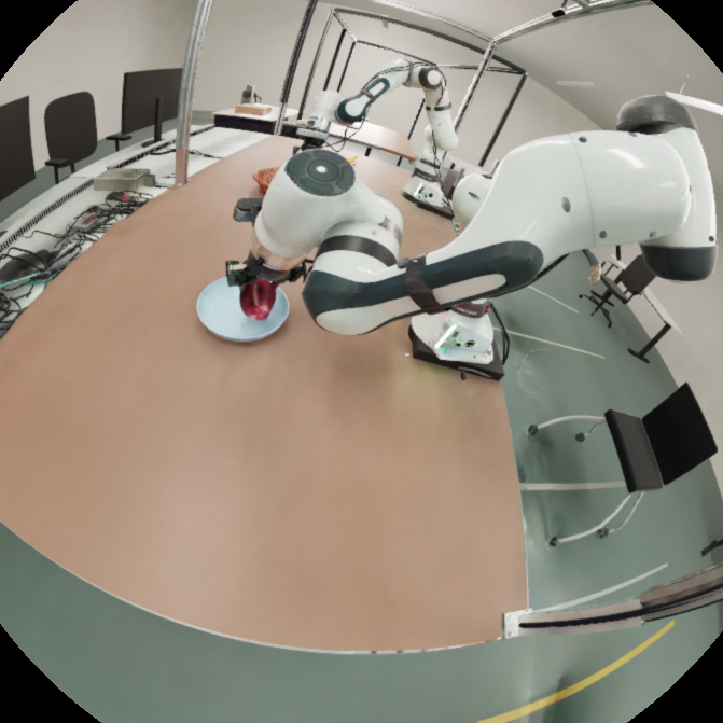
[request] Would the point at (304, 594) be more than 0.5 m from the camera in this shot?
A: Yes
B: No
[reply] B
[request] How much more distant than the point at (657, 269) is the point at (474, 489)?
A: 0.162 m
B: 0.585 m
C: 0.085 m
D: 0.308 m
[reply] D
[request] For this image, determine the depth of the point at (510, 407).
A: 2.818 m
B: 4.466 m
C: 1.778 m
D: 7.078 m
[reply] C
